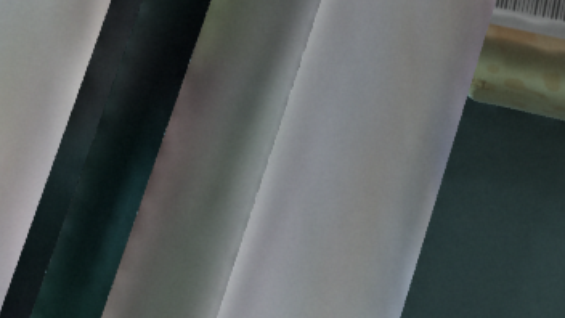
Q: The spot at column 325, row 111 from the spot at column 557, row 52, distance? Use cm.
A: 29.5 centimeters.
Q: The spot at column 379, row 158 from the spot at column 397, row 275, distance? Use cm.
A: 4.6 centimeters.
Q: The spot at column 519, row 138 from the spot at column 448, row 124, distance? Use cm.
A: 24.9 centimeters.
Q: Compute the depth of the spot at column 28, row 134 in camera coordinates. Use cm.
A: 35.6 centimeters.
